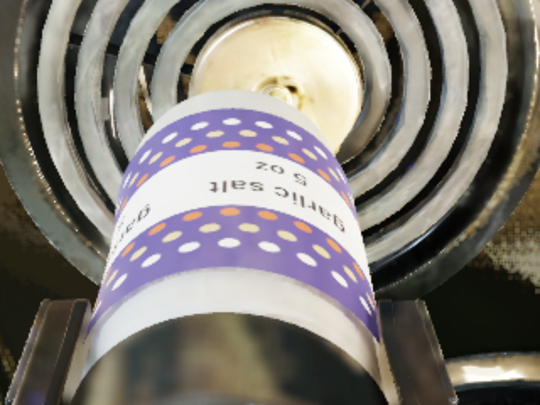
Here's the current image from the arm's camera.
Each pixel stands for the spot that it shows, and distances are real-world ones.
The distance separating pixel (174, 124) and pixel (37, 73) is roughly 13.4 centimetres.
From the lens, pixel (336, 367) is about 12.0 centimetres away.
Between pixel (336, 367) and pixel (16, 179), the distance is 23.2 centimetres.
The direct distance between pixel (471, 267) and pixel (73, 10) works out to 16.3 centimetres.
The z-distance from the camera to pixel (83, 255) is 34.3 centimetres.
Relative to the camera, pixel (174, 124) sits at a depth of 19.0 centimetres.
